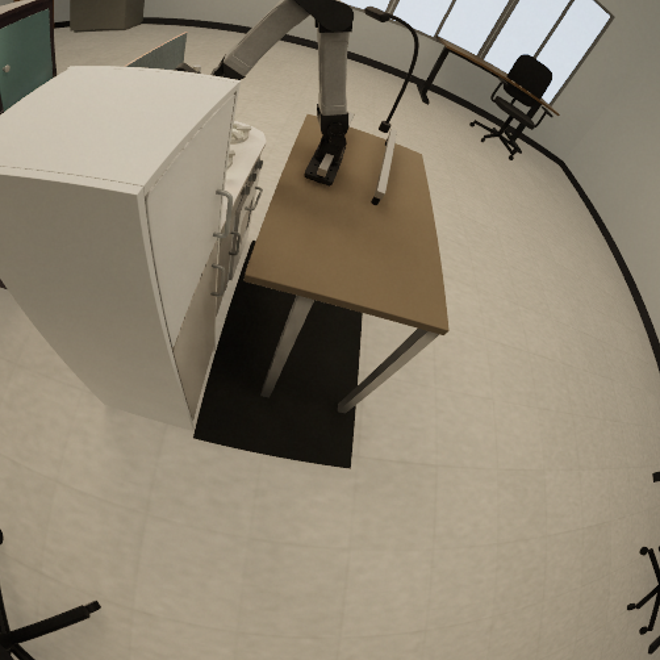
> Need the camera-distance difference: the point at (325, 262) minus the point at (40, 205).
Approximately 0.387 meters.
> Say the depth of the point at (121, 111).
Approximately 0.284 meters.
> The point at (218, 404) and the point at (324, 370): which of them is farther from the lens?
The point at (324, 370).
